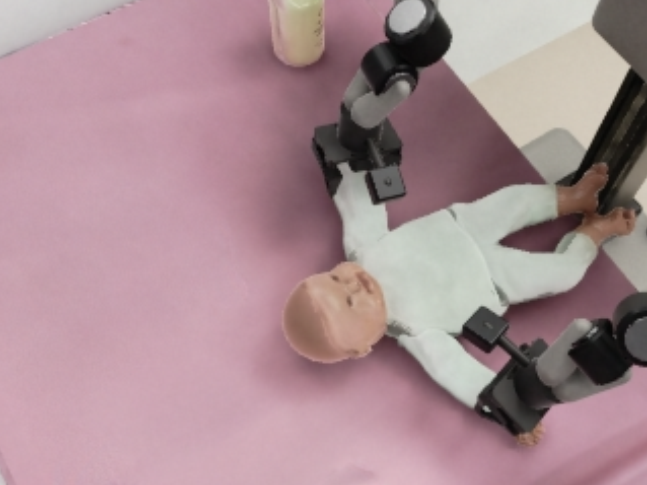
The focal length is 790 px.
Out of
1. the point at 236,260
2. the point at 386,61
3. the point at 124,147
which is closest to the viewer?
the point at 386,61

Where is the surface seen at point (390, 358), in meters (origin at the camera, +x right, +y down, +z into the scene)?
(0.089, 0.153, 1.029)

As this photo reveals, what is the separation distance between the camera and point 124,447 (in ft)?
3.21

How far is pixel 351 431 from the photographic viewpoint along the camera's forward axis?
984 millimetres

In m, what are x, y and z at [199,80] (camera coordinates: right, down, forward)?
(-0.191, -0.249, 1.246)

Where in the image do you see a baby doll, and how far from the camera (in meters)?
[323, 313], 0.931 meters

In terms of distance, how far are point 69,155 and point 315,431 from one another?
55.2 cm

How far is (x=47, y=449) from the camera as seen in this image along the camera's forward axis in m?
0.98

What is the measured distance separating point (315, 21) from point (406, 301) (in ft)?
1.49

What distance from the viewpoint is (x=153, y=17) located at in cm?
130.5

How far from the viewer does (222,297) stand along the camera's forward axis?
107.3 cm

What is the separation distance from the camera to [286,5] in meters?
1.15

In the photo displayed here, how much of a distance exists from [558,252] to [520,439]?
0.841 ft

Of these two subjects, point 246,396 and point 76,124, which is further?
point 76,124

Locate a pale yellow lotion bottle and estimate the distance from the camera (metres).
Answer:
[295, 35], 1.192 metres

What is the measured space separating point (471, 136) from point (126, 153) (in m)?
0.51

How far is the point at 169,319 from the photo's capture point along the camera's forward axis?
1.06 meters

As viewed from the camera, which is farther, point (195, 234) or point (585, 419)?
point (195, 234)

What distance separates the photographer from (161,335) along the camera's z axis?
41.26 inches
